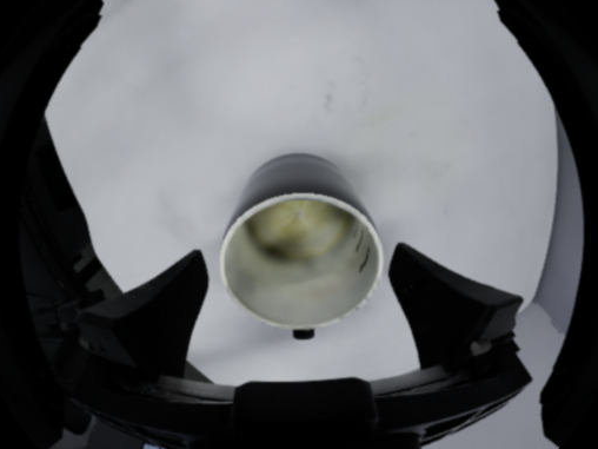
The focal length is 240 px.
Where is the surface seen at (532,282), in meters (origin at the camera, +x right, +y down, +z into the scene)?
(0.404, 0.100, 0.259)

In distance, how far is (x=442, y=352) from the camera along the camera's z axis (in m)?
0.068

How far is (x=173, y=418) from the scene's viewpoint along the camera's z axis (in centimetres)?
3.1

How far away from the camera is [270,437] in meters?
0.025

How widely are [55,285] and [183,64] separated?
17.33 inches

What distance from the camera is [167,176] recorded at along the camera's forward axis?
0.181 meters

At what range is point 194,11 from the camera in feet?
0.402

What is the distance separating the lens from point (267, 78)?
15.3cm

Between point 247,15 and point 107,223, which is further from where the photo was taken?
point 107,223

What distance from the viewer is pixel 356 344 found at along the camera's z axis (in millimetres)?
277

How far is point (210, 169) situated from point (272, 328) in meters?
0.188

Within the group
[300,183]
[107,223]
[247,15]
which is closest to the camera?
[300,183]

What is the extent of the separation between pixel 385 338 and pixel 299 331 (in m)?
0.190

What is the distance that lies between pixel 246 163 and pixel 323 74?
0.299ft

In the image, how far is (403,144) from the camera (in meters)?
0.175

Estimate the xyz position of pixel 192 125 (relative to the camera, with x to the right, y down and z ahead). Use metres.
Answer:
(-0.085, -0.079, 0.165)

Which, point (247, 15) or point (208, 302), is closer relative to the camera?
point (247, 15)
